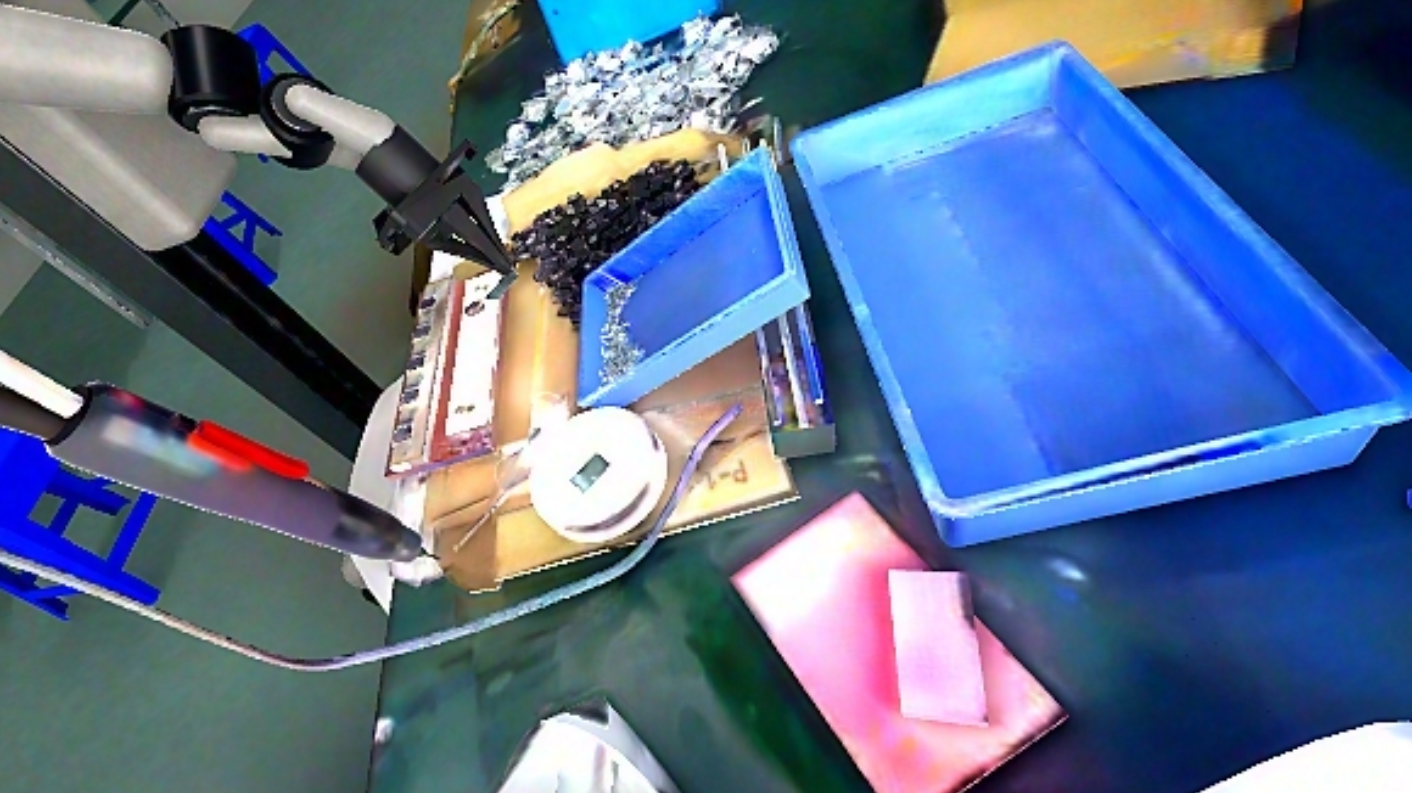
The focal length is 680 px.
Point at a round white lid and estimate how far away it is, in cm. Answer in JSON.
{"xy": [604, 429], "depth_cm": 54.9}
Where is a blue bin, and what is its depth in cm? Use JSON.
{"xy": [687, 312], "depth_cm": 57.7}
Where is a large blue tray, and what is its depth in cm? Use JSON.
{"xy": [1040, 317], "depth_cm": 49.4}
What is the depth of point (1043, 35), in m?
0.666
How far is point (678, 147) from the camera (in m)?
0.771
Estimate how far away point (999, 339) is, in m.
0.496
